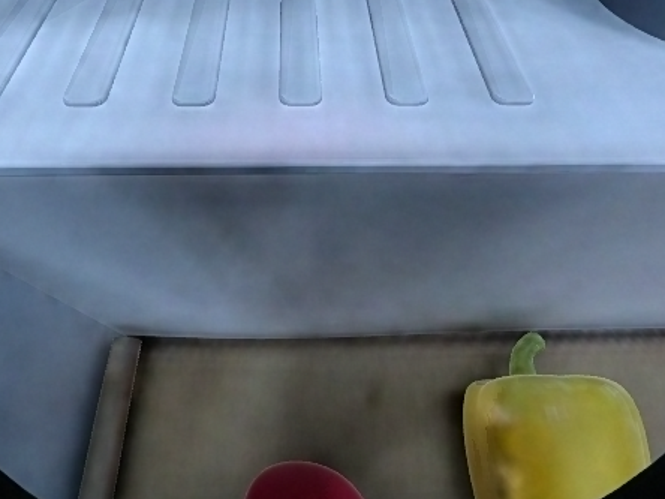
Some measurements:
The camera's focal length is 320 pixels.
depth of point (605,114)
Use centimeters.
6.3 centimeters.
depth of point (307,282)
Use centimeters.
8.9 centimeters.
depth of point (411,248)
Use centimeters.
7.7 centimeters.
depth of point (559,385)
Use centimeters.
9.1 centimeters.
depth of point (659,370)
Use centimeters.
14.1 centimeters.
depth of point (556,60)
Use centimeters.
7.0 centimeters.
